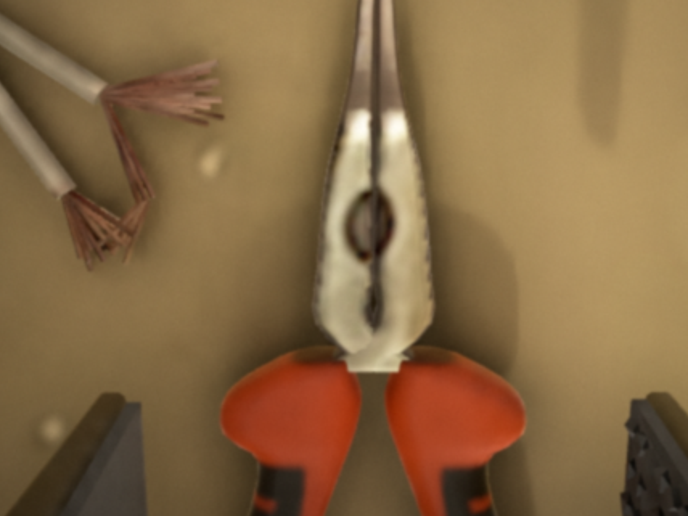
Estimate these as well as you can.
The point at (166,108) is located 72 mm from the end effector's fingertips.
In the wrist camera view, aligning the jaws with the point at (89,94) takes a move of 52 mm to the left and 51 mm up.
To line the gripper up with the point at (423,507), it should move 7 mm to the right and 17 mm down.
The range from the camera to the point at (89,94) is 145 mm.
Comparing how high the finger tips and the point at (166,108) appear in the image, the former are lower.
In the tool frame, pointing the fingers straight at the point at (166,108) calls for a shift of 39 mm to the left and 49 mm up.
